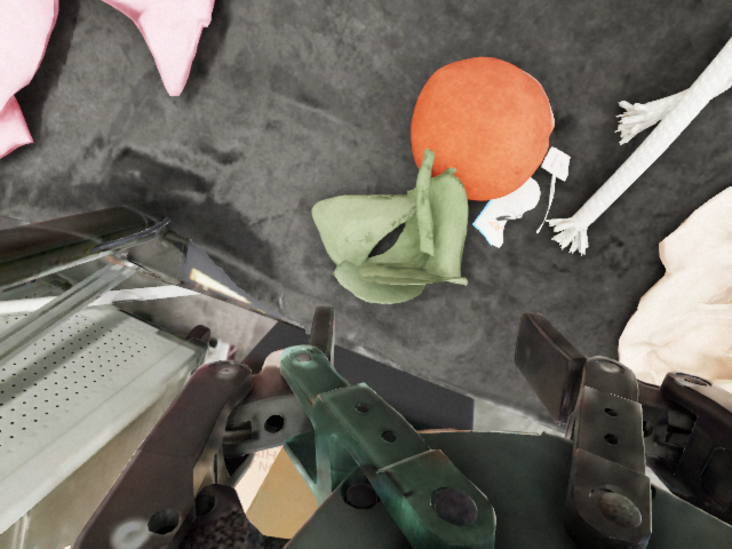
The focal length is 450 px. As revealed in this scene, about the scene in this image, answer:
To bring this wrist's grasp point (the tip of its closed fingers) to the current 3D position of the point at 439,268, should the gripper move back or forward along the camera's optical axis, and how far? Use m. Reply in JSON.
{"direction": "forward", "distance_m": 0.127}

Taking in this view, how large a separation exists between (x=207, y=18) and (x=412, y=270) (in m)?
0.211

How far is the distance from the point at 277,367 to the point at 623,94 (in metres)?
0.277

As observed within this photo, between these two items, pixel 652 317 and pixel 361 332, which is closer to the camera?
pixel 652 317

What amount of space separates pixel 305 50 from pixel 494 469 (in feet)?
0.967

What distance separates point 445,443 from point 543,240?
247 mm

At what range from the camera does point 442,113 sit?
24.7 cm

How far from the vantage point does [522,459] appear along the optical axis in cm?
9.1

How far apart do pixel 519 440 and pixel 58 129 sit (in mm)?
404

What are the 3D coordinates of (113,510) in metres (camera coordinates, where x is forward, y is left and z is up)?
(0.073, 0.041, -0.039)

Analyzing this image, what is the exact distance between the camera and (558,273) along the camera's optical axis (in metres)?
0.316

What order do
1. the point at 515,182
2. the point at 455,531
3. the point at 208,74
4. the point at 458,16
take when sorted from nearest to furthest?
the point at 455,531
the point at 515,182
the point at 458,16
the point at 208,74

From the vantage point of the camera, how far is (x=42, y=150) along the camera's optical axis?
35.5cm

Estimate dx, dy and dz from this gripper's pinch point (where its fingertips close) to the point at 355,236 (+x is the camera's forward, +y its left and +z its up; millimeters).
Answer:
(136, 30, 46)

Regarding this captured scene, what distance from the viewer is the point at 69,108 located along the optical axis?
34.7cm

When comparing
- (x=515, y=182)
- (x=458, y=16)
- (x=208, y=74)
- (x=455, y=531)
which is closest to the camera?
(x=455, y=531)

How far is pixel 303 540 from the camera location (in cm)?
7.3

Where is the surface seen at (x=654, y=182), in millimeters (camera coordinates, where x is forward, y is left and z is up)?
(288, -186, 59)

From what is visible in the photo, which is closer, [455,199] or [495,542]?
[495,542]

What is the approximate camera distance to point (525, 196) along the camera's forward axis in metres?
0.304

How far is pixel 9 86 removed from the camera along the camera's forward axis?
318mm

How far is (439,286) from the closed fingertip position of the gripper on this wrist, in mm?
166

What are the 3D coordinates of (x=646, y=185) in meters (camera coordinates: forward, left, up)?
(0.289, -0.181, 0.057)

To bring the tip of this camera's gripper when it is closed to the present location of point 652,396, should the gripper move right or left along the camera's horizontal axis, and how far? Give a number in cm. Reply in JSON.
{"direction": "right", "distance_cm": 5.5}

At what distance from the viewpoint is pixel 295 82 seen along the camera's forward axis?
1.012ft

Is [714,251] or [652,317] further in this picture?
[652,317]

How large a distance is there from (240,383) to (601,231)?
10.88 inches
